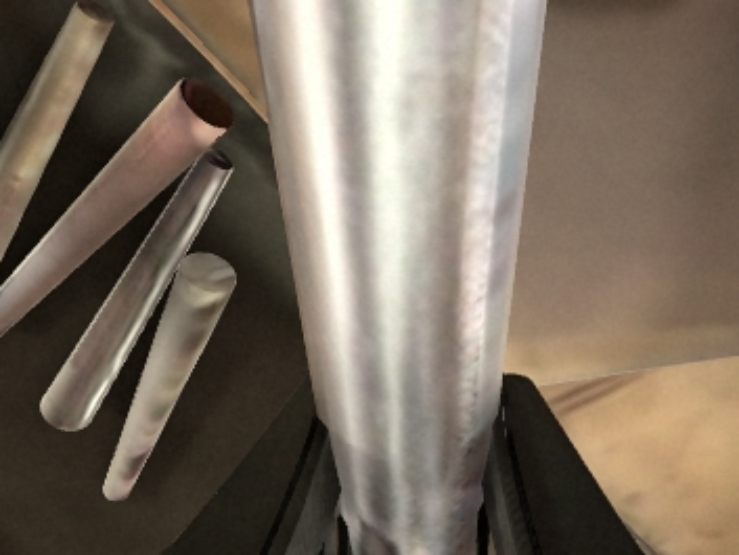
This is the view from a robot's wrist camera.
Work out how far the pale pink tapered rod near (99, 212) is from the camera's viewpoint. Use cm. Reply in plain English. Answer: The camera is separated from the pale pink tapered rod near (99, 212) by 32.2 cm.
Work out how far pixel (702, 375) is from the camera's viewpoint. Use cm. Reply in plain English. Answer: The camera is separated from pixel (702, 375) by 17.6 cm.
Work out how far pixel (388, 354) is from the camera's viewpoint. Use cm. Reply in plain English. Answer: The camera is separated from pixel (388, 354) by 7.2 cm.
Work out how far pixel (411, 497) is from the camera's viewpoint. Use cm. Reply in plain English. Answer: The camera is separated from pixel (411, 497) by 8.6 cm.
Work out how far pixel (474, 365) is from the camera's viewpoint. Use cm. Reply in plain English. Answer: The camera is separated from pixel (474, 365) by 7.6 cm.
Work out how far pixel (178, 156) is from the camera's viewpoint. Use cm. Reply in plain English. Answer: The camera is separated from pixel (178, 156) by 30.2 cm.
